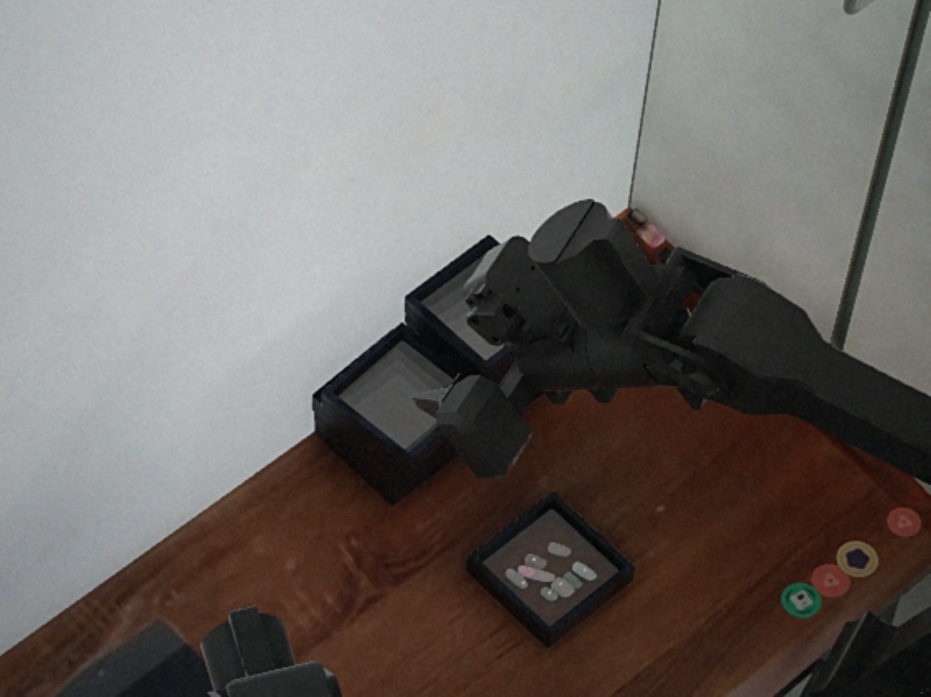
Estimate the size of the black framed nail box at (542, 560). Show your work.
Physical span: about 9.1 cm
Opposite edges: (508, 526), (593, 611)
Span in the image = sqrt((593 - 508)^2 + (611 - 526)^2) = 120 px
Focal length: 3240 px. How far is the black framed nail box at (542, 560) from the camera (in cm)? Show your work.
Depth = focal length * physical span / span in the image = 3240 * 9.1 / 120 = 245.7 cm
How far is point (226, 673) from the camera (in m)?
2.110
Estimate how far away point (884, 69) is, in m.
2.236
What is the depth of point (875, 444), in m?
2.003
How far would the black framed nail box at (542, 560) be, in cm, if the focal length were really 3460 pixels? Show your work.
Depth = focal length * physical span / span in the image = 3460 * 9.1 / 120 = 262.4 cm
